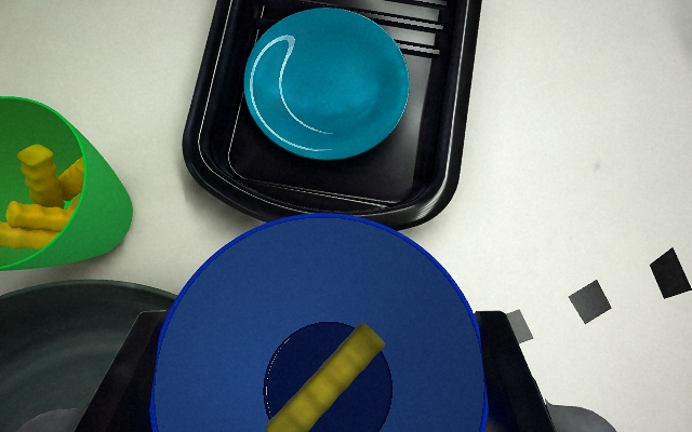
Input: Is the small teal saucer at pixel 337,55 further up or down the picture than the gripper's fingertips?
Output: Up
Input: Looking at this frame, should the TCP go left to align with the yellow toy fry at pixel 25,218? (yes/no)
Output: Yes
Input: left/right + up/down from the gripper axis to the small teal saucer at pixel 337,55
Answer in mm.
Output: Right by 1mm, then up by 29mm
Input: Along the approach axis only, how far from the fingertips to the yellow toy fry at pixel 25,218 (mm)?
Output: Around 103mm
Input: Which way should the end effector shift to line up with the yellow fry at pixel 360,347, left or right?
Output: Right
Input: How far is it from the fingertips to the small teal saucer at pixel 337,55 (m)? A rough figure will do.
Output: Around 0.21m
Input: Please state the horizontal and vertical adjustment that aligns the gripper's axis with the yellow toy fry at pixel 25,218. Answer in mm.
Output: Left by 152mm, then down by 29mm
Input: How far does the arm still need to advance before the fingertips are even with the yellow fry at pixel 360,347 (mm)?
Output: Around 25mm
